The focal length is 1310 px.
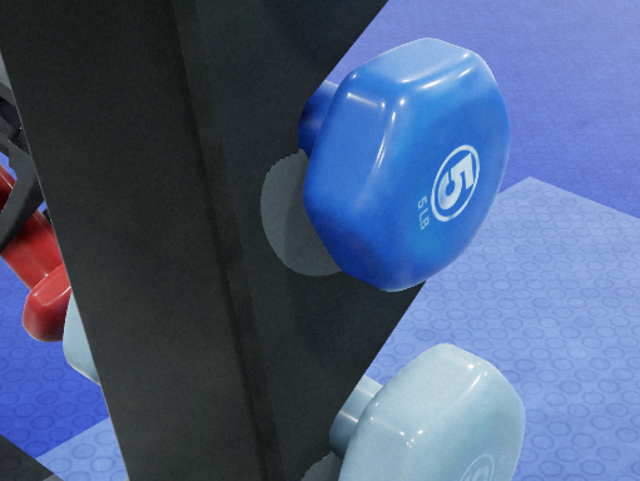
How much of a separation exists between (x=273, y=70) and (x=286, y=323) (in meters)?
0.089

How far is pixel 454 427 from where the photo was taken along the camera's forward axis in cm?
43.8

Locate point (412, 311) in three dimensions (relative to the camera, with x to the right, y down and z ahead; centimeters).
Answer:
(12.4, 9.4, 174.0)

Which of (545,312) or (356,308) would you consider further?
(545,312)

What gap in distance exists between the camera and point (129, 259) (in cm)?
42.6

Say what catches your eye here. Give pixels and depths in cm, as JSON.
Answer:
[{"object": "blue hex dumbbell", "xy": [375, 196], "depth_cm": 36.7}]

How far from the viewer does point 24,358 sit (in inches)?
64.60

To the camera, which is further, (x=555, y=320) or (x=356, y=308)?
(x=555, y=320)

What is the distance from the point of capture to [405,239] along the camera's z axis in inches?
14.94

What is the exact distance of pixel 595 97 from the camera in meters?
2.361

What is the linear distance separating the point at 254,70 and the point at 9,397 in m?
1.281

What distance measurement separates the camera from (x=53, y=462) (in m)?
1.467

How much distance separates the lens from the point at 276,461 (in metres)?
0.441

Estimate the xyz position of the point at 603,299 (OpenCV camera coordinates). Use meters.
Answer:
(0.385, 0.081, 1.767)

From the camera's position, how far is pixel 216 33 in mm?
346

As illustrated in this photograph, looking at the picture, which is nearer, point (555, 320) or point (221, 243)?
point (221, 243)

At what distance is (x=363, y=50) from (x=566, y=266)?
0.853m

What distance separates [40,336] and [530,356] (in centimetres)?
109.2
